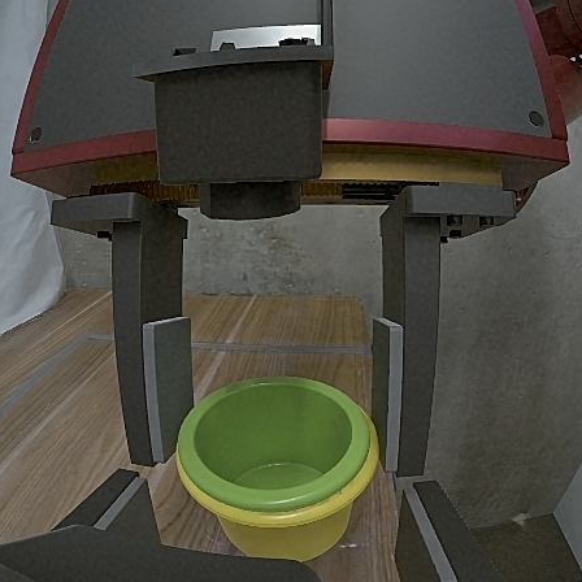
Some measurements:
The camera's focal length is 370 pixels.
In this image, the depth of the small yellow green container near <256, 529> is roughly 3.1 in.
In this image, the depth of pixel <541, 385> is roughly 29.9 in.
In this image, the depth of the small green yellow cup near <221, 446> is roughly 4.2 in.
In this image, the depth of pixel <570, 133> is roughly 21.9 in.
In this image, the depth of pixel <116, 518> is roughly 2.7 in.
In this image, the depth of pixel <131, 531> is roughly 2.9 in.
